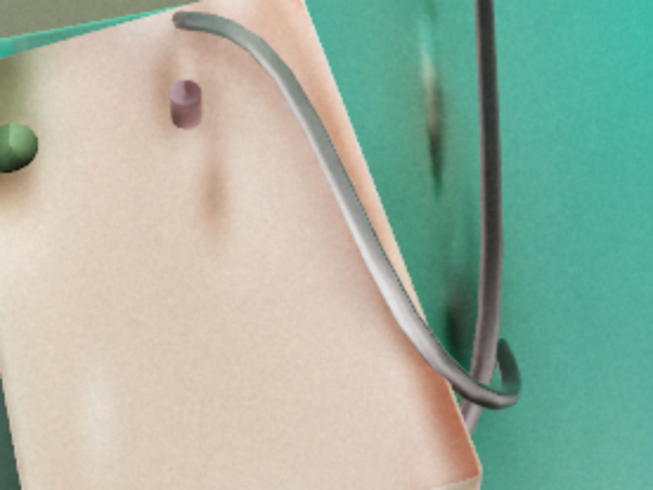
- depth of the point at (17,297)
A rough figure will do.
- 28 cm
- I want to know how far the point at (344,316) is from the camera. A rough figure will do.
- 27 cm
- Which one's nearer, the point at (48,105) or the point at (152,472)?
- the point at (152,472)
- What's the camera's distance to the point at (105,306)? A rough figure will do.
- 28 cm
- Estimate the distance between the camera and the point at (240,261). A rough figure will do.
- 28 cm
- How far back from the lens is the point at (296,316)? A rough figure will do.
- 27 cm
- How far is it from the point at (240,261) over to the point at (152,472)? A rough figure will do.
- 5 cm
